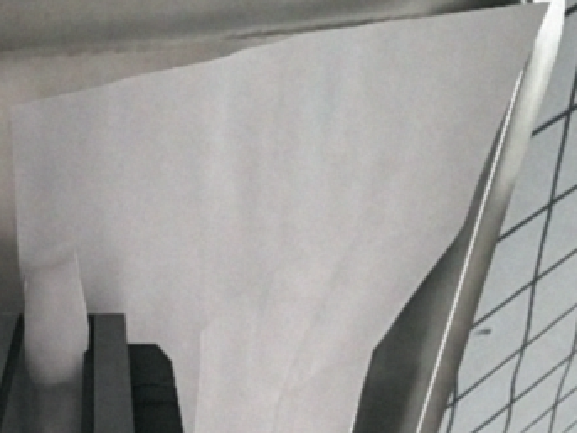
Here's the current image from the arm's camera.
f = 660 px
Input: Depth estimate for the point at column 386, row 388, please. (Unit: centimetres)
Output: 24.8 cm
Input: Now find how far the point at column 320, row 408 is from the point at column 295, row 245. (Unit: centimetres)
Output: 8.8 cm
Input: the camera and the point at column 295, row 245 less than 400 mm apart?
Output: yep
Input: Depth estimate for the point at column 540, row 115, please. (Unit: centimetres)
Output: 26.2 cm
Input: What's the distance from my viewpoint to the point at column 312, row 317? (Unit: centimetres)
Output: 19.0 cm
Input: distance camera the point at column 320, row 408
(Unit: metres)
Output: 0.228 m
